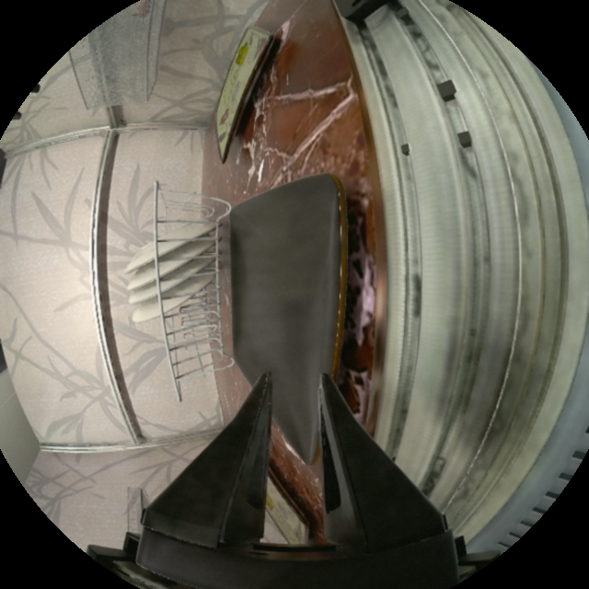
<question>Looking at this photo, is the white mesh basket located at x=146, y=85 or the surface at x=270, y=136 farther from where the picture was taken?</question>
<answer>The white mesh basket located at x=146, y=85 is farther.</answer>
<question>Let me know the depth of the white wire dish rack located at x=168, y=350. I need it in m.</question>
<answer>Estimated at 0.280 m.</answer>
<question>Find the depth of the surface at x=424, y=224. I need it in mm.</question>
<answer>Looks like 80 mm.</answer>
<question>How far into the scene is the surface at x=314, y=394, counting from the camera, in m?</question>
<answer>About 0.145 m from the camera.</answer>
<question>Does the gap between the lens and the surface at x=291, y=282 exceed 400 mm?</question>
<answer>No.</answer>
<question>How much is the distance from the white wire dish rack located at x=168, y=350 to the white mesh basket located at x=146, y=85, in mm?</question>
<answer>Around 585 mm, point to point.</answer>
